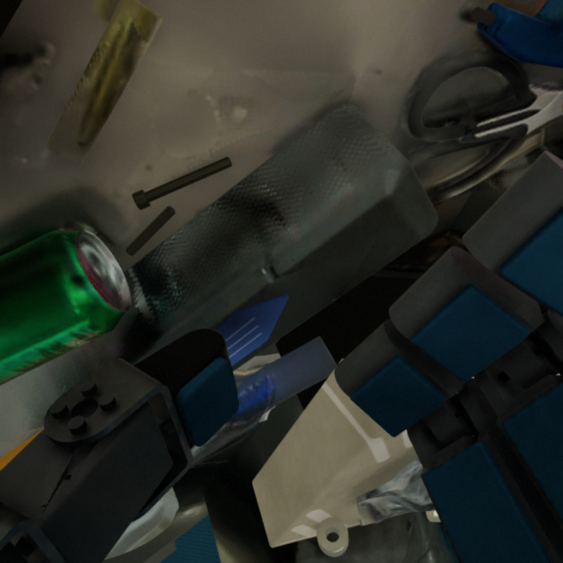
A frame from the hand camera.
How far is the grey handled scissors at pixel 526,107 from where the picture was taken in mm?
Answer: 306 mm.
Camera-to-dark grey bolt at pixel 223,163 range in mm?
Answer: 265 mm.
the surface at 500,372 vs the off-white spacer at pixel 329,525, which is further away
Answer: The off-white spacer at pixel 329,525.
Which object lies further away from the lens, the surface at 221,492 or the surface at 435,342?
Answer: The surface at 221,492.
Give the depth of the surface at 540,261 relative to the camera. Give it in mm.
Answer: 97 mm.
How much more distant than the surface at 523,352 is the surface at 276,368 in mm?
Answer: 166 mm.
Say whether the surface at 450,130 is located less than 200 mm from the camera that shot this.
Answer: No.
what is distance between the dark grey bolt at pixel 223,163 and the surface at 540,261
Give it in mm.
Answer: 199 mm.
